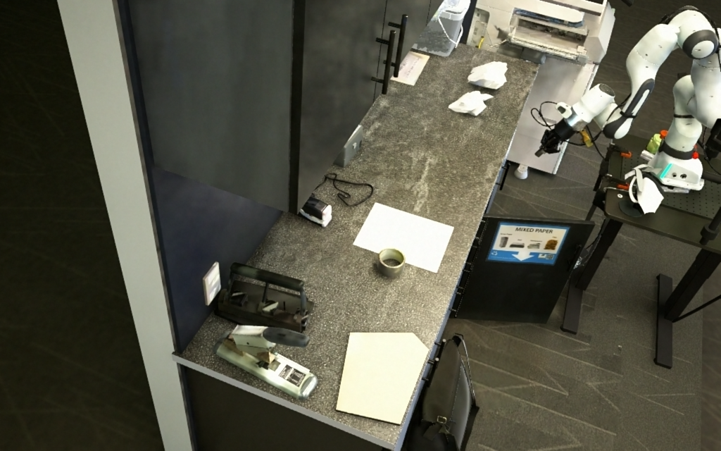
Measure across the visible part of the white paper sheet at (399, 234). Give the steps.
Physical size ≈ 28.1 cm
Endpoints: (364, 223), (444, 250)
Size in pixels = √((444 − 364)² + (250 − 223)²) = 84 px
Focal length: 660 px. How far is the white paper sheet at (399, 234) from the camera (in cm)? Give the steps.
Distance = focal length × physical size ÷ size in pixels = 660 × 28.1 ÷ 84 = 220.8 cm
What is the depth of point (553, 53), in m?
3.032
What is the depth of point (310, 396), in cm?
175.0
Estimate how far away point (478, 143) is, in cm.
260.5
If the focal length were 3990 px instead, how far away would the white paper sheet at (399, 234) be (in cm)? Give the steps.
Distance = focal length × physical size ÷ size in pixels = 3990 × 28.1 ÷ 84 = 1334.8 cm
